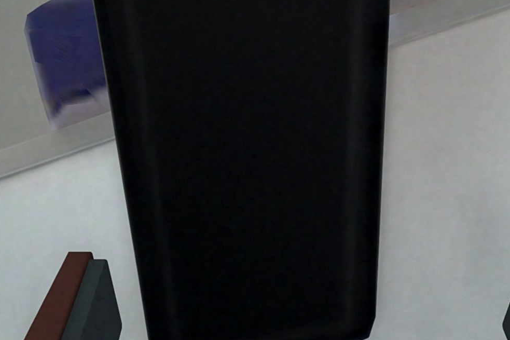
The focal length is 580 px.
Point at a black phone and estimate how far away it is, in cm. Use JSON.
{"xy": [273, 66], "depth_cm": 13.4}
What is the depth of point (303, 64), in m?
0.134
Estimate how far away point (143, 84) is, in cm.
13.6
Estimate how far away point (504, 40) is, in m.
0.142
